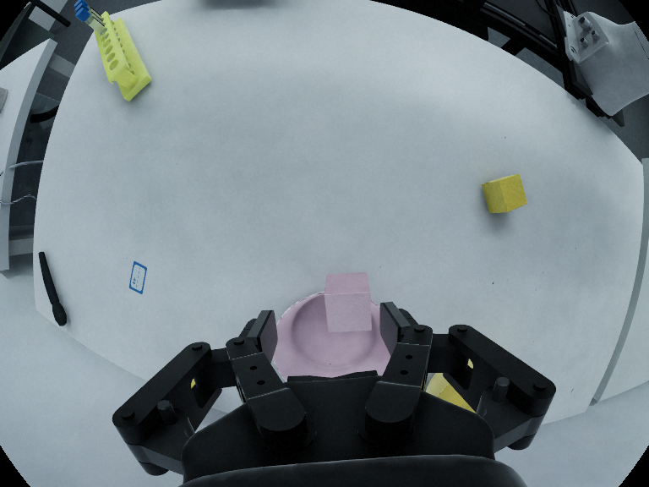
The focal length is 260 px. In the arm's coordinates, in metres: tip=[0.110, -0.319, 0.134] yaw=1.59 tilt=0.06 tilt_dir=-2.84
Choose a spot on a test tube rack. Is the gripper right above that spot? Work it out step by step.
Test tube rack: pixel (123, 68)
Going straight down, the gripper lands at: (327, 303)
Error right in the picture ≈ -0.230 m
Error up in the picture ≈ 0.272 m
Picture right, in the arm's axes = (cos(yaw), sin(yaw)) = (cos(1.59), sin(1.59)) = (-0.019, 1.000)
Picture up, in the arm's axes = (-sin(yaw), cos(yaw)) = (-1.000, -0.019)
Move = error right × picture right + error up × picture up = -0.230 × (-0.019, 1.000) + 0.272 × (-1.000, -0.019) = (-0.268, -0.235) m
Target = tip + move = (0.110, -0.319) + (-0.268, -0.235) = (-0.158, -0.554) m
Length of the move = √((-0.268)² + (-0.235)²) = 0.356 m
Lined up (within 0.02 m)? 0.356 ≥ 0.02, so no
